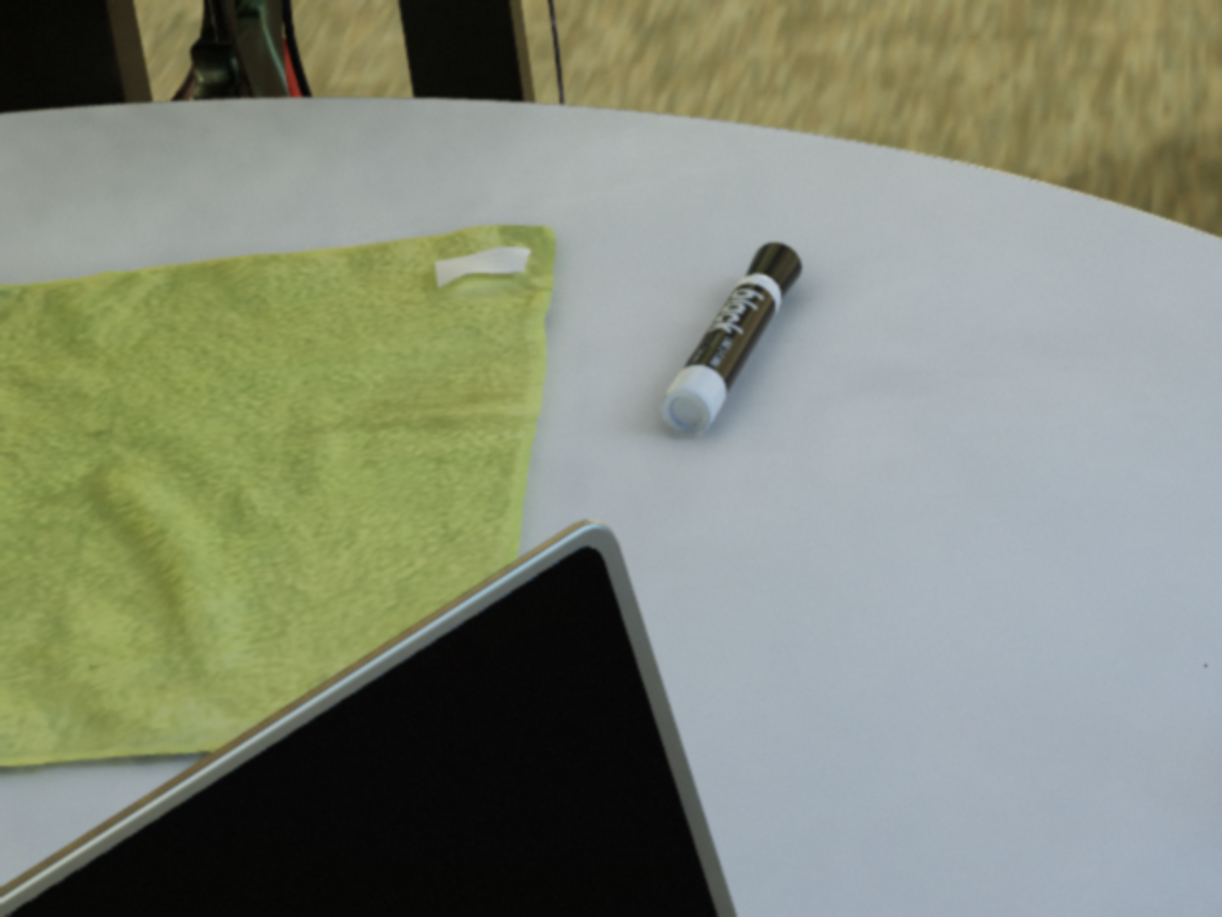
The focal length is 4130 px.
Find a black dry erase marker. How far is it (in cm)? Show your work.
Position in the image: (699, 383)
Edge pixels: (700, 340), (744, 367)
Apparent size = sqrt((744 - 700)**2 + (367 - 340)**2) = 52 px
True size ~ 1.8 cm
Depth = focal length * true size / apparent size = 4130 * 1.8 / 52 = 143.0 cm
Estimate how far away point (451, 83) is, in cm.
295.1
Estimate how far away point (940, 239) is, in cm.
153.0
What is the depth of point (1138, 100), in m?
3.384
